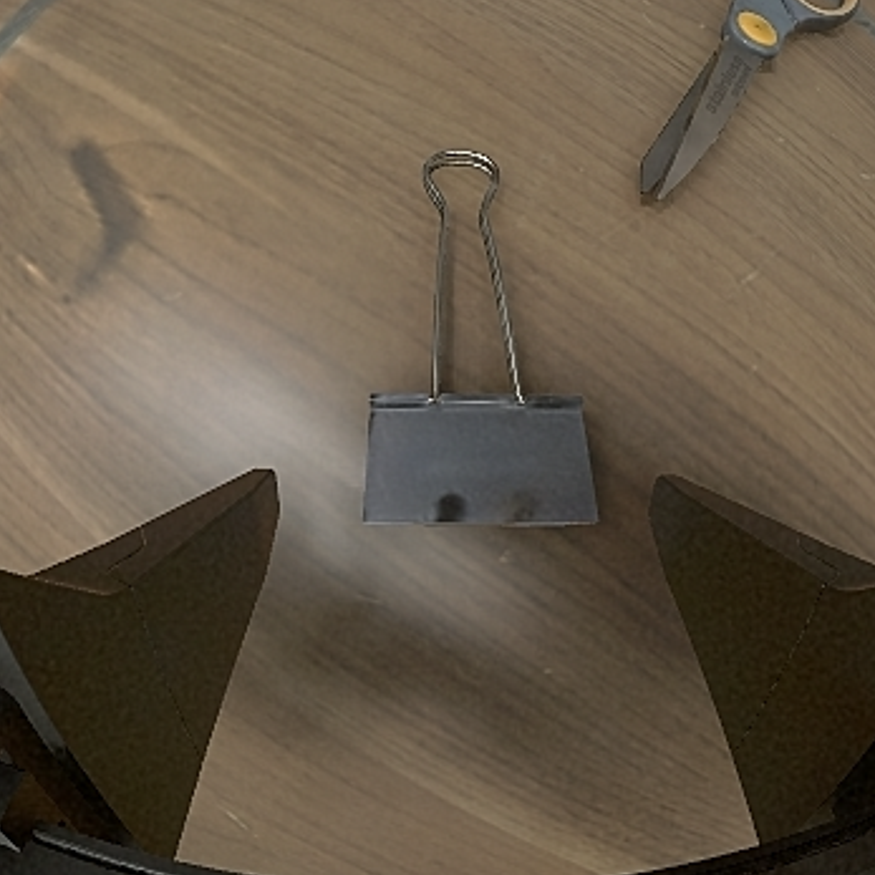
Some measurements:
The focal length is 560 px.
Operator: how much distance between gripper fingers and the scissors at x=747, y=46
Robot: 7 in
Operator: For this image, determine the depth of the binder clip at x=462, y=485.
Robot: 5 in
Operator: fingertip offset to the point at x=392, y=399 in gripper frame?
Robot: 1 in left, then 0 in up, then 1 in forward
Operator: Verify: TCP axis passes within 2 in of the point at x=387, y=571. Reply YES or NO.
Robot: YES
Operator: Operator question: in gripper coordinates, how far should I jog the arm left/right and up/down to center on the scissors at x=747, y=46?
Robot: 4 in right, then 5 in up
